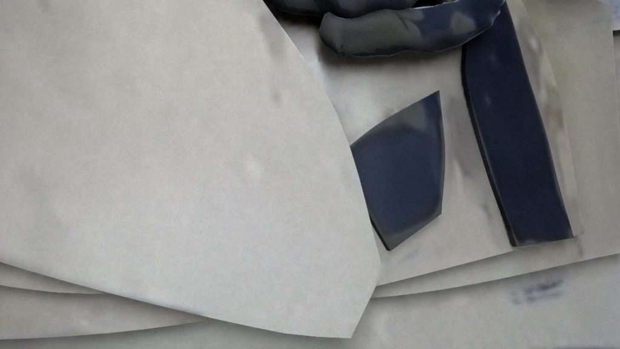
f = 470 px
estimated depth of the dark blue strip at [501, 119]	5.8 inches
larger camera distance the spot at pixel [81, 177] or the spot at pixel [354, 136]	the spot at pixel [354, 136]
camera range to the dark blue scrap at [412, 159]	5.3 inches
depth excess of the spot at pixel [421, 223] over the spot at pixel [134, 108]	1.3 inches
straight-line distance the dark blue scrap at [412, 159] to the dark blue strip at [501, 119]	1.5 inches
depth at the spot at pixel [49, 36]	3.8 inches
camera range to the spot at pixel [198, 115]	4.2 inches
